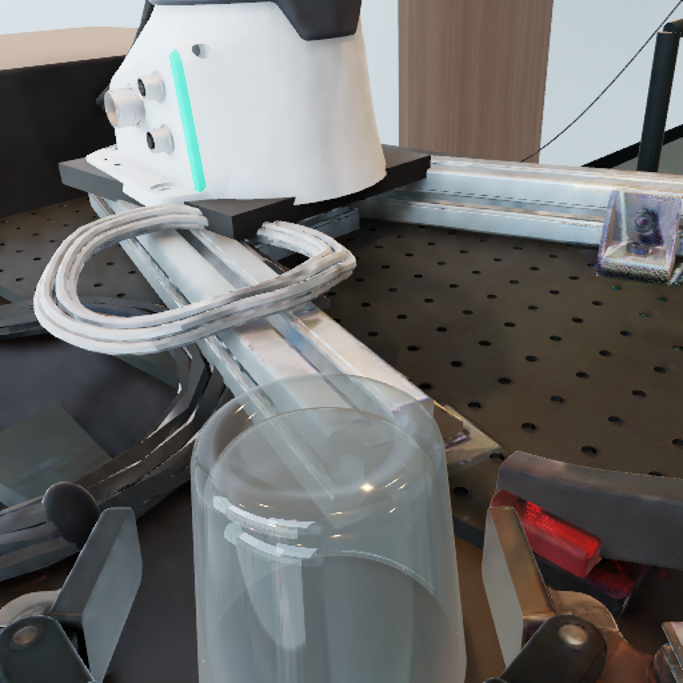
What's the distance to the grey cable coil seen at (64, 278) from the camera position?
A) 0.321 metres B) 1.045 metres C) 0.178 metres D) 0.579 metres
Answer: A)
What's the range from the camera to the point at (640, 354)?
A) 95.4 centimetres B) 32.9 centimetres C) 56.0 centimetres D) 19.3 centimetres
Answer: B)
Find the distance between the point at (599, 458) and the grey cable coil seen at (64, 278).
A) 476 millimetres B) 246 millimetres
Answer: B)
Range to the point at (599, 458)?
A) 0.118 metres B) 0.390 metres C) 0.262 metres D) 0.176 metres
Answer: C)
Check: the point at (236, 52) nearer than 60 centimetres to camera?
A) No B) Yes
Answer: B)
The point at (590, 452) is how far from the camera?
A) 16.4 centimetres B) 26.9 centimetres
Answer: B)
